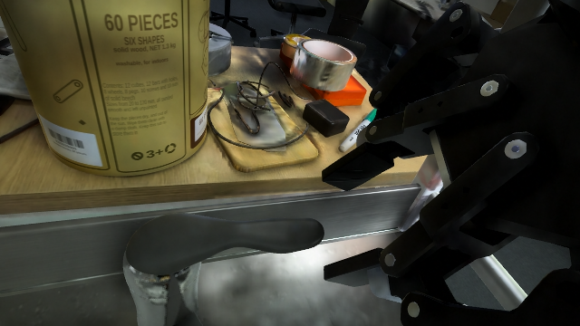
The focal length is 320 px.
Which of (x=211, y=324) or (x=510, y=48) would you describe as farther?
(x=211, y=324)

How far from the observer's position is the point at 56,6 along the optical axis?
22.9 centimetres

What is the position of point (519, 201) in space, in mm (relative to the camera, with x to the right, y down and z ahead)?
(68, 11, 95)

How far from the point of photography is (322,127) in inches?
18.36

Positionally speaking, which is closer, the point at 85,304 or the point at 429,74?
the point at 429,74

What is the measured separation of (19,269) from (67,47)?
172mm

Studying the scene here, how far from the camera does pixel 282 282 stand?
0.292 m

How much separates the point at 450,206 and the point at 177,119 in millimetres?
292

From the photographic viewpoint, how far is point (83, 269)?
0.844 ft

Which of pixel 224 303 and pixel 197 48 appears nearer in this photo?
pixel 224 303

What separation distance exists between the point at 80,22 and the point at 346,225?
0.951 feet

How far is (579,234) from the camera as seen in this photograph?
0.080m

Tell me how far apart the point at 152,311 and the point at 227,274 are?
9.3 centimetres

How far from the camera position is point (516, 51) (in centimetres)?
11.1

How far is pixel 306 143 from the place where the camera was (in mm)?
433

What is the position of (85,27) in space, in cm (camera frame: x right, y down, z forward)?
(-15.4, -10.2, 24.1)

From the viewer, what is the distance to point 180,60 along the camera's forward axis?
0.298 meters

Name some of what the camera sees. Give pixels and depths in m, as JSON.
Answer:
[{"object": "black power adapter", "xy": [338, 122], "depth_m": 0.460}, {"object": "tape roll", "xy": [333, 69], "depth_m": 0.492}, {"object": "tap lever", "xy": [188, 244], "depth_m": 0.180}]
